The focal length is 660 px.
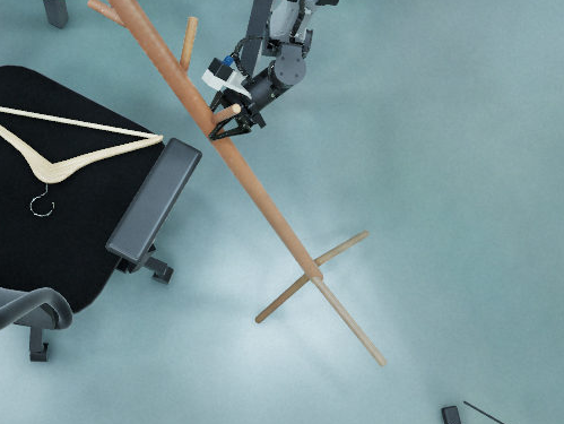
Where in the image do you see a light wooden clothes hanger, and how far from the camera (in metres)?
[45,170], 1.459 metres

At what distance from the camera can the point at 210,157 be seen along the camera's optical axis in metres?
2.042

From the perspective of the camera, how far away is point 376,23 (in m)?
2.313

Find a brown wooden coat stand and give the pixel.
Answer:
[172, 74]

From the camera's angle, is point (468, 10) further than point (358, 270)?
Yes

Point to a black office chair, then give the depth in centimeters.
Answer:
[86, 247], 143.5 centimeters

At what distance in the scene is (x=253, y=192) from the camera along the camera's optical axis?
137.3 cm

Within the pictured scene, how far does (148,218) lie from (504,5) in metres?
1.781

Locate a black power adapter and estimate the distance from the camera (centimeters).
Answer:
(449, 418), 189.1 centimeters

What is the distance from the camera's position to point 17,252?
140.6 cm

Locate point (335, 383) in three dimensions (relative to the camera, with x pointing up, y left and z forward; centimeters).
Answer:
(-49.0, -15.1, 189.4)

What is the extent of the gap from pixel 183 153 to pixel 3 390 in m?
0.898

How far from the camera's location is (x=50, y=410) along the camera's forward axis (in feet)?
5.703

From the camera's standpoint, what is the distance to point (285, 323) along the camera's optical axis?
1.922 metres

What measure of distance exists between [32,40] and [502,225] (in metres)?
1.597

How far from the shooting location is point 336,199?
2075mm

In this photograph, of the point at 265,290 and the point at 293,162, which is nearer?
the point at 265,290

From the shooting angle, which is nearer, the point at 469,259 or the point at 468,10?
the point at 469,259

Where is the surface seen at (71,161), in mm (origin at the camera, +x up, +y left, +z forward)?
(113, 467, 1479)

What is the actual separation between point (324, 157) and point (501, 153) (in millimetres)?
616

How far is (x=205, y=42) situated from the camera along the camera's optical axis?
216.5cm
